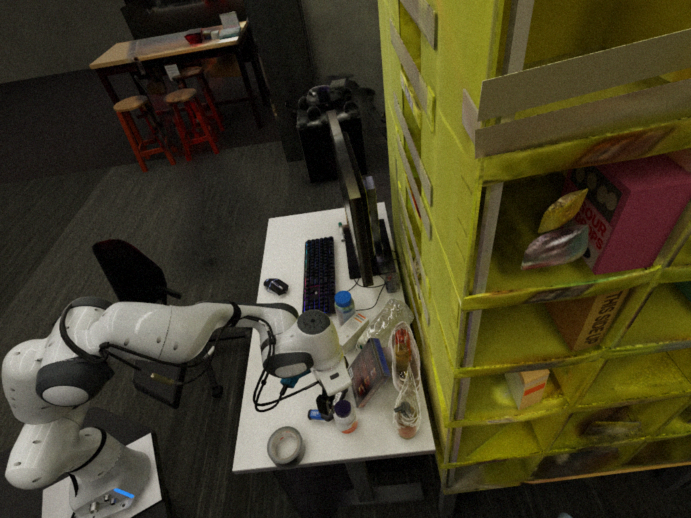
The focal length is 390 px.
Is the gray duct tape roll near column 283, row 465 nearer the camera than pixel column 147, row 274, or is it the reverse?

The gray duct tape roll near column 283, row 465.

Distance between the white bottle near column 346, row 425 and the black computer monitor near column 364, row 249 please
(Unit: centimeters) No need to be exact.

Around 54cm.

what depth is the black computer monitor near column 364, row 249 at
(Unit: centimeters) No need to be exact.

Around 129cm.

